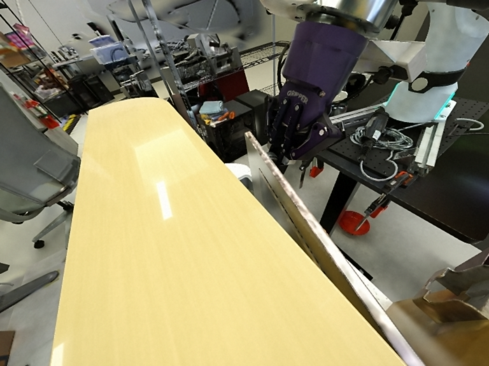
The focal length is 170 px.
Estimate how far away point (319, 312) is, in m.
0.090
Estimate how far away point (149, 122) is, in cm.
28.3
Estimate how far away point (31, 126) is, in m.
1.062
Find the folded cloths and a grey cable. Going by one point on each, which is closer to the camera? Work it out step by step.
Folded cloths: pixel (210, 110), depth ≈ 133.3 cm
Grey cable: pixel (386, 129), depth ≈ 57.0 cm
Depths: 57.0 < 133.3
Answer: grey cable
